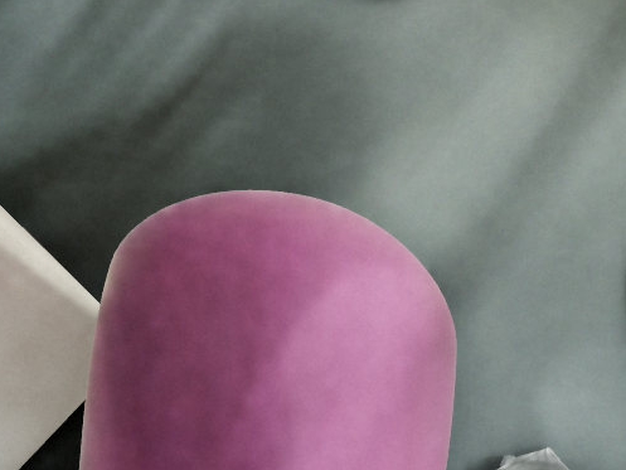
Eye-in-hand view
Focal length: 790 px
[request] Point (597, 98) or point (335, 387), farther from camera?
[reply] point (597, 98)
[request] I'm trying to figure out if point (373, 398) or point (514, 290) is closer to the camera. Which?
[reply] point (373, 398)
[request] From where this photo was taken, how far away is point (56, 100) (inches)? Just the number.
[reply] 5.3
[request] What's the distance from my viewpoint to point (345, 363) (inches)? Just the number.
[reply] 2.5
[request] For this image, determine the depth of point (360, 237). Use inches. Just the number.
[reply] 2.9
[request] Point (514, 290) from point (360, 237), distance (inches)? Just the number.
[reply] 1.3
